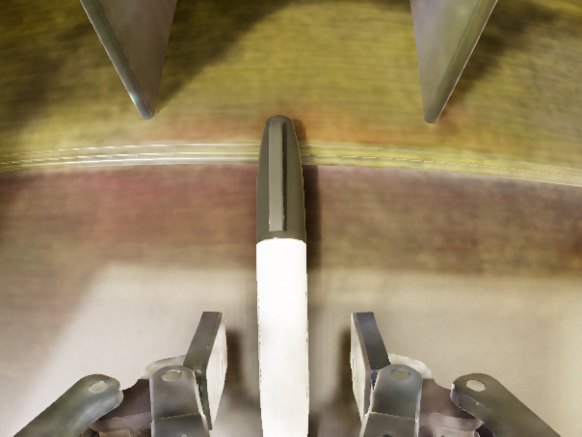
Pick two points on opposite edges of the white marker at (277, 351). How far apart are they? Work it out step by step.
Actual size: about 1.7 cm
Edge pixels: (259, 352), (308, 351)
Size in pixels = sqrt((308 - 259)^2 + (352 - 351)^2) = 49 px
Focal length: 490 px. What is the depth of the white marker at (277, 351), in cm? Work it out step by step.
Distance = focal length * actual size / size in pixels = 490 * 1.7 / 49 = 17.0 cm
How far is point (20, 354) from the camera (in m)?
0.181
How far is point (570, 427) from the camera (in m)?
0.174
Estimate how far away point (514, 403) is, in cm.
10.6
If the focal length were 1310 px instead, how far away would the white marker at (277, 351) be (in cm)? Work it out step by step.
Distance = focal length * actual size / size in pixels = 1310 * 1.7 / 49 = 45.4 cm
